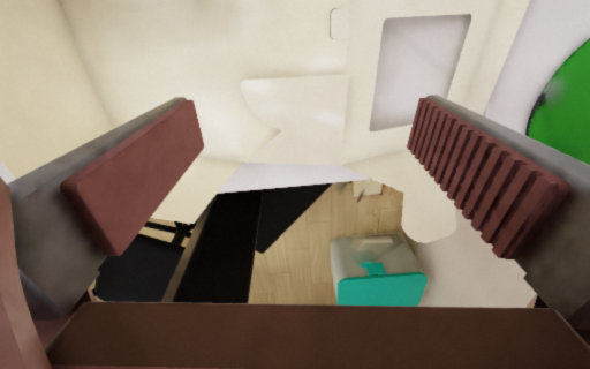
Along the camera's viewing axis, the translucent plastic bin at column 390, row 246 is 55.9 inches out.
Along the camera's viewing axis, the spot at pixel column 195, row 68 is 7.2 inches out.
Along the camera's viewing axis, the spot at pixel column 232, row 147 is 8.2 inches out.
Along the camera's viewing axis, the spot at pixel column 103, row 280 is 40.0 inches out.
Along the camera's viewing axis, the spot at pixel column 364, row 211 is 55.6 inches out.
